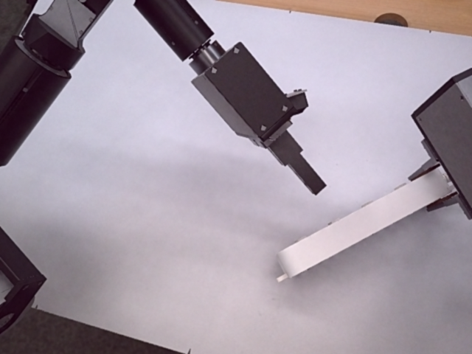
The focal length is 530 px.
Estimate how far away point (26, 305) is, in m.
0.52
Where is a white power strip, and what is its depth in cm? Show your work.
Pixel: (378, 212)
Edges: (354, 211), (367, 237)
Span in the image = sqrt((367 - 354)^2 + (237 - 211)^2) = 29 px
True span ≈ 3.0 cm
Depth = focal length * true span / span in the image = 530 * 3.0 / 29 = 54.8 cm
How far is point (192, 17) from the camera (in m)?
0.51
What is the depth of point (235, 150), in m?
0.70
